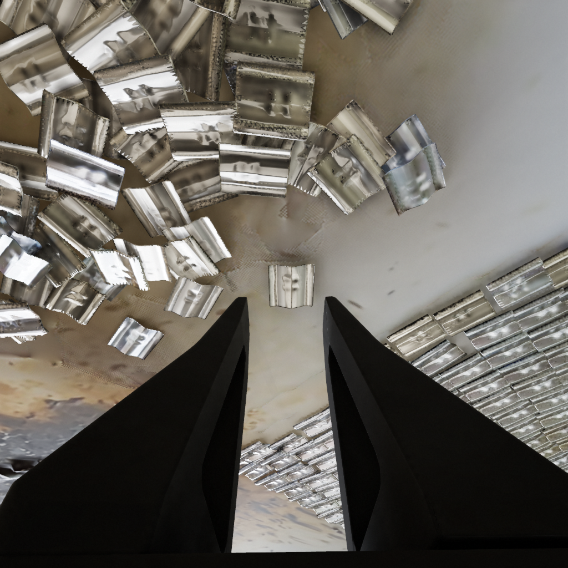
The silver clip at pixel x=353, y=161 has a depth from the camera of 3.8 in.
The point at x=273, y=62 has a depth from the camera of 3.4 in.
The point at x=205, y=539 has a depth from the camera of 2.5 in.
